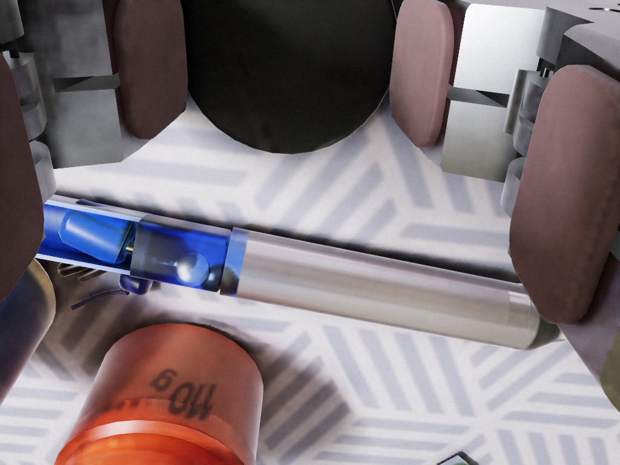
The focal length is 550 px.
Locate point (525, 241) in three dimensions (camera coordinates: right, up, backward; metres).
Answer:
(0.030, -0.001, -0.076)

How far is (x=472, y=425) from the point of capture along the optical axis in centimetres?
23.2

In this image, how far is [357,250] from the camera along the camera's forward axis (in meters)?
0.187

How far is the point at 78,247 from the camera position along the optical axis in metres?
0.169

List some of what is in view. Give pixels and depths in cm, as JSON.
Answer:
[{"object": "dark purple bottle stopper", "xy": [128, 281], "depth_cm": 18.6}]

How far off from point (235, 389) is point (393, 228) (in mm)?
77

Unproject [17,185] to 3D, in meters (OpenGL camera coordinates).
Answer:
(-0.039, 0.006, -0.073)

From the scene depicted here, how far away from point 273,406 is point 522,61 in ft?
0.561

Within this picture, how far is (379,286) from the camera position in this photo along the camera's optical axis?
17.0 cm

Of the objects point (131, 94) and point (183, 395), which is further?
point (183, 395)

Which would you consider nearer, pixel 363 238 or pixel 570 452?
pixel 363 238

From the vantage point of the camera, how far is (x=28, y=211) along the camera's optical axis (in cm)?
7.6

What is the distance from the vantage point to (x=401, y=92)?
129mm

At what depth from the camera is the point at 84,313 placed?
20.1cm

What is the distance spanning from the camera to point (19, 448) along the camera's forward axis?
0.238 m

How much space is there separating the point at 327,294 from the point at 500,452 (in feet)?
0.429

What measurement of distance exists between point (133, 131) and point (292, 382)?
136 millimetres

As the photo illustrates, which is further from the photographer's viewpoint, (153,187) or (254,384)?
(254,384)
